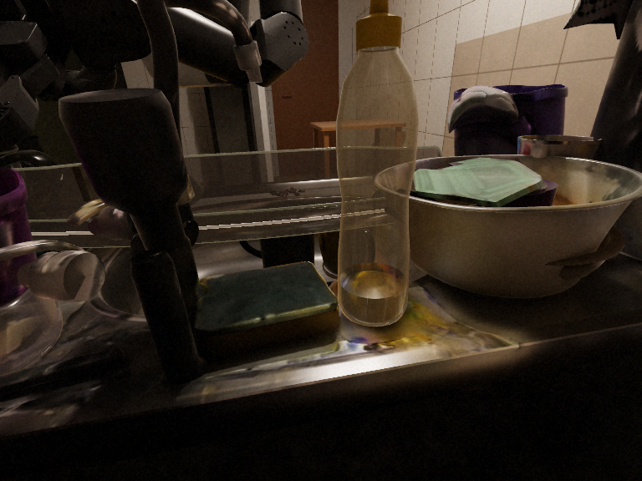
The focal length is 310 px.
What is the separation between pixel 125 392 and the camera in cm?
20.0

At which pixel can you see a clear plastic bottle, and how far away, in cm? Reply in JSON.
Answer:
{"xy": [376, 185], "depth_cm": 20.7}

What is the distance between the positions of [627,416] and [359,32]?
2.629 feet

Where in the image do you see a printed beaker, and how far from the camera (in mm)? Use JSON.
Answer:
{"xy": [570, 149], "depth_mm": 356}

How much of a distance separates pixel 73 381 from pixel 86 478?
85.3cm

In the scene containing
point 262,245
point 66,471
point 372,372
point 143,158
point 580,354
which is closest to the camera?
point 143,158

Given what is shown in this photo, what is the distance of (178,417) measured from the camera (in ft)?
0.622

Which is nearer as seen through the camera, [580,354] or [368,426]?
[580,354]

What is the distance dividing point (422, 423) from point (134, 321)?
0.872 metres

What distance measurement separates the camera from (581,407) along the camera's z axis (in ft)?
2.165

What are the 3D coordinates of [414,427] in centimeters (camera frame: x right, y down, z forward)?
(26.1, 52.2, 86.7)

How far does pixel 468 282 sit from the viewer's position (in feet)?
0.933

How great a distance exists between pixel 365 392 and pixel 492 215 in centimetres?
15.7

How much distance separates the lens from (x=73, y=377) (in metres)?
0.223

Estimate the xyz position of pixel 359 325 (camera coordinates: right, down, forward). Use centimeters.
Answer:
(3.3, 7.2, 26.3)

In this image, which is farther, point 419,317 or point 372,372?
point 419,317

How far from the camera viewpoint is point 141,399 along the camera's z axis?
191 millimetres

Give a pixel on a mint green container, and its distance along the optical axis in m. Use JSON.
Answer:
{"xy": [485, 176], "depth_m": 0.307}

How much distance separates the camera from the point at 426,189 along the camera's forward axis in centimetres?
28.9

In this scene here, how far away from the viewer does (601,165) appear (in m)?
0.314
